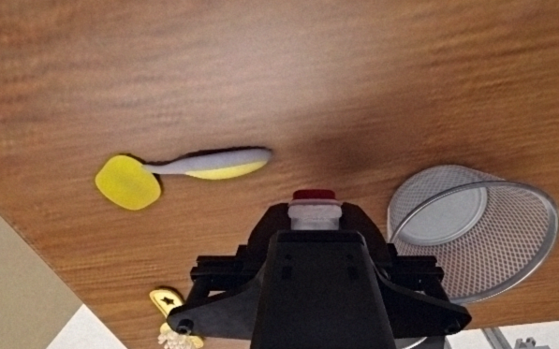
Estimate depth: the spot at (x=144, y=249).
A. 10.4 inches
B. 3.9 inches
C. 2.4 inches
D. 6.3 inches
A
Estimate depth: the spot at (x=242, y=145).
A. 8.0 inches
B. 36.1 inches
C. 17.0 inches
D. 76.4 inches
A
Estimate depth: the spot at (x=59, y=161).
A. 8.9 inches
B. 4.5 inches
C. 2.3 inches
D. 1.2 inches
A
Estimate depth: the spot at (x=127, y=151).
A. 8.5 inches
B. 5.4 inches
C. 3.4 inches
A
